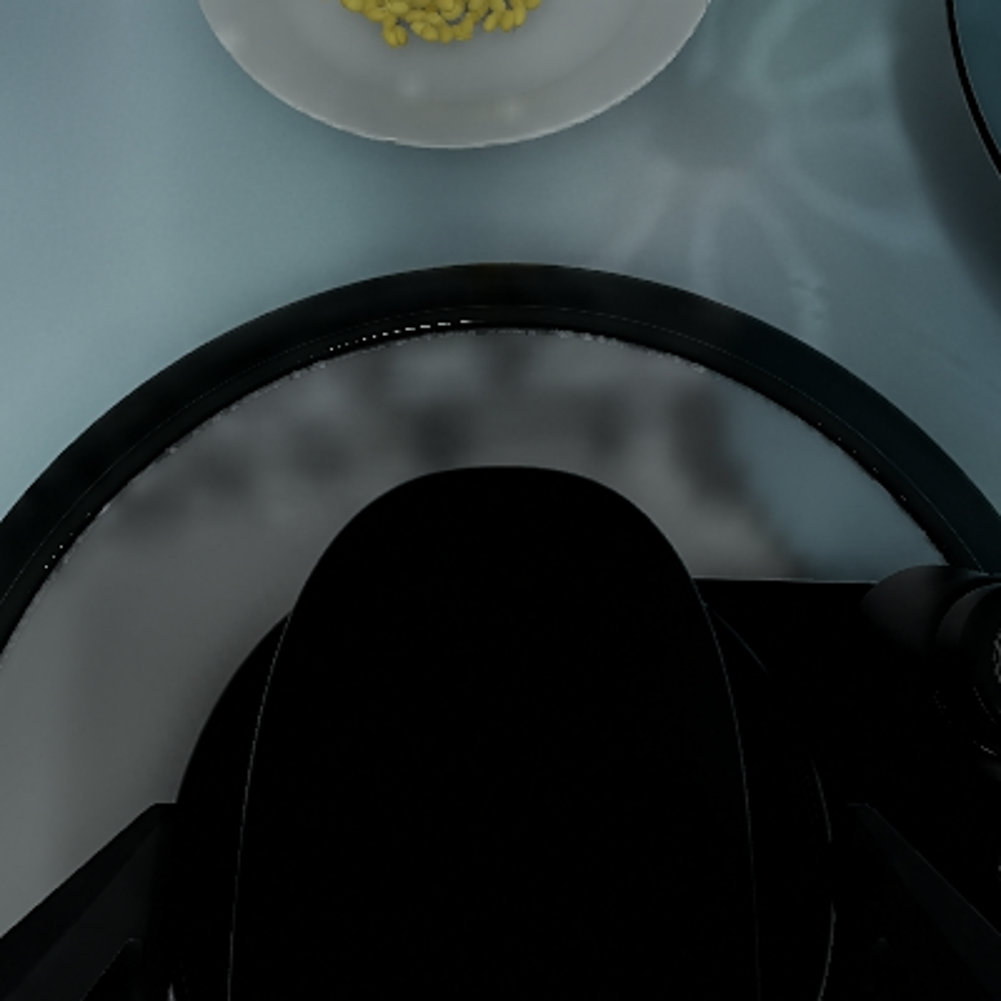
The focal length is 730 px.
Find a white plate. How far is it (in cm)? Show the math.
Location: (271, 43)
Endpoints: (247, 73), (657, 73)
Span in pixels = 657 - 247 = 410 px
True span: about 10.9 cm
Depth = focal length * true span / span in pixels = 730 * 10.9 / 410 = 19.4 cm
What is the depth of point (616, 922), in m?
0.077
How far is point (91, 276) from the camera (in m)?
0.196
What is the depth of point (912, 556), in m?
0.140
